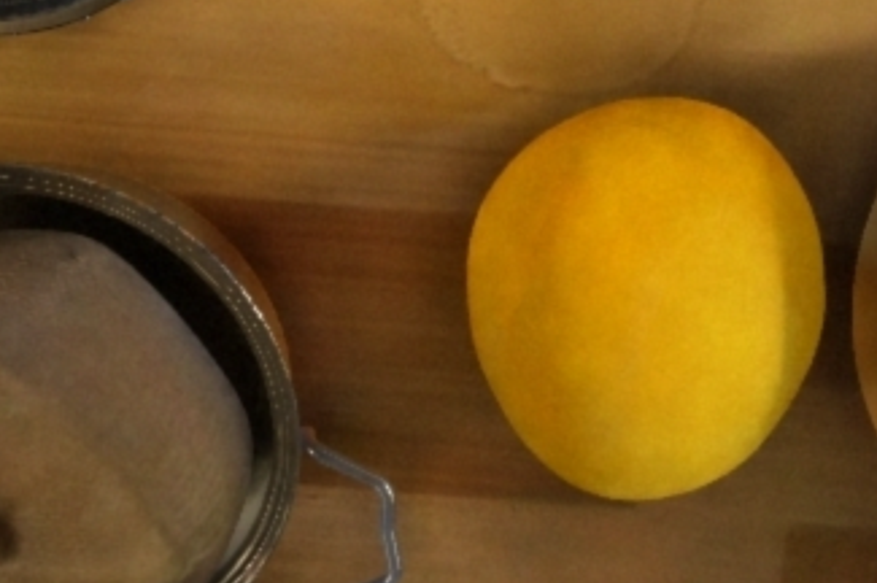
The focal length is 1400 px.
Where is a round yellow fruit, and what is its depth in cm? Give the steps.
Location: (616, 257)
Endpoints: (577, 115), (721, 474)
Apparent size = sqrt((721 - 577)^2 + (474 - 115)^2) = 387 px
True size: about 6.3 cm
Distance from the camera = focal length * true size / apparent size = 1400 * 6.3 / 387 = 22.8 cm
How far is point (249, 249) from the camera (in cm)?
27.3
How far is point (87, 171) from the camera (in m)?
0.26
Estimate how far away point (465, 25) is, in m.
0.26
